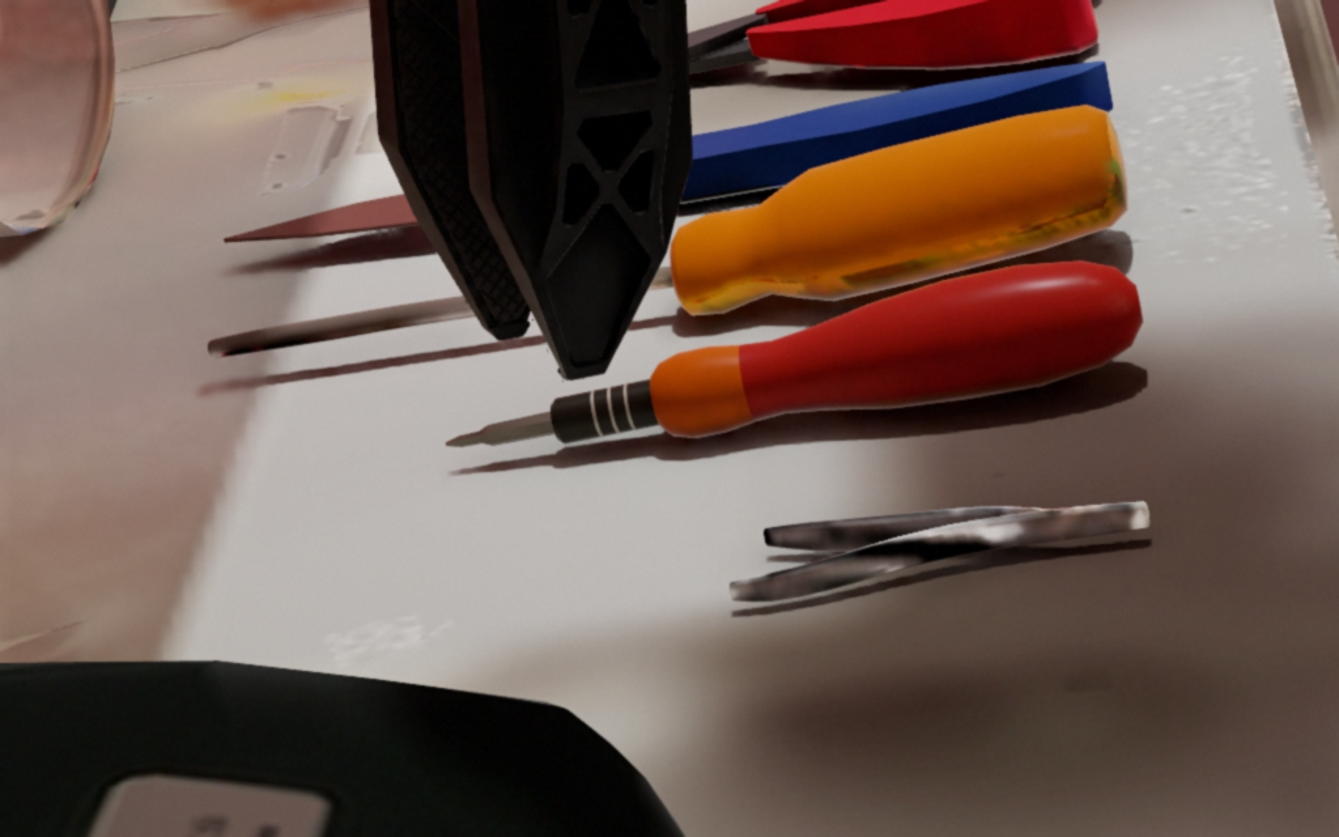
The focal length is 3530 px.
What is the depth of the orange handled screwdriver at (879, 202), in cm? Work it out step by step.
Real size ≈ 2.8 cm
Edge pixels: (867, 153), (900, 285)
Apparent size = √((900 - 867)² + (285 - 153)²) = 136 px
Distance from the camera = focal length · real size / apparent size = 3530 · 2.8 / 136 = 72.7 cm
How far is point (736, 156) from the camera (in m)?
0.771
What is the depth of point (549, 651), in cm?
60.8
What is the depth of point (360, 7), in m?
0.959
